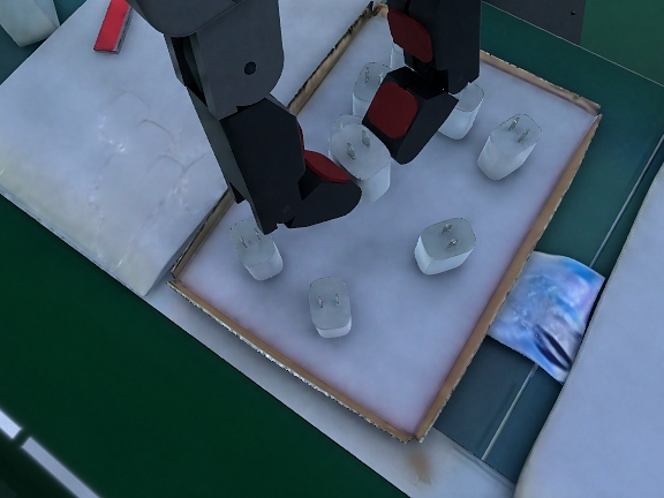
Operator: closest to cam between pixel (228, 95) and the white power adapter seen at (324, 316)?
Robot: pixel (228, 95)
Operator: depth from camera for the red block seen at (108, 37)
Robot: 51.7cm
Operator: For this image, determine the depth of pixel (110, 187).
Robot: 47.1cm
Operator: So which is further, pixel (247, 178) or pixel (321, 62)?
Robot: pixel (321, 62)
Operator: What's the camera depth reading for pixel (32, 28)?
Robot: 52.5cm
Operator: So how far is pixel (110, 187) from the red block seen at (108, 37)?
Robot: 17.2cm
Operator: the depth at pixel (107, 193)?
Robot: 46.9cm
